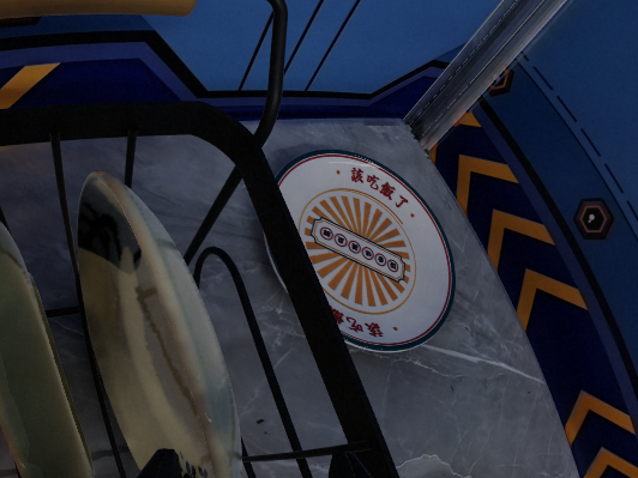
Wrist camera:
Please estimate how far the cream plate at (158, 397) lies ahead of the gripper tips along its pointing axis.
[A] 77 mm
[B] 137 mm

A

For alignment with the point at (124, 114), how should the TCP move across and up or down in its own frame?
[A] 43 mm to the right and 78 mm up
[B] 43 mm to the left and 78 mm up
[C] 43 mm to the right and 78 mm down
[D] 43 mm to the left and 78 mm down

B

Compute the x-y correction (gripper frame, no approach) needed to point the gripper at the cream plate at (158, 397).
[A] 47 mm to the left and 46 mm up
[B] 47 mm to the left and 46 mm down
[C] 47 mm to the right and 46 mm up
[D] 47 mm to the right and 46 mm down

B

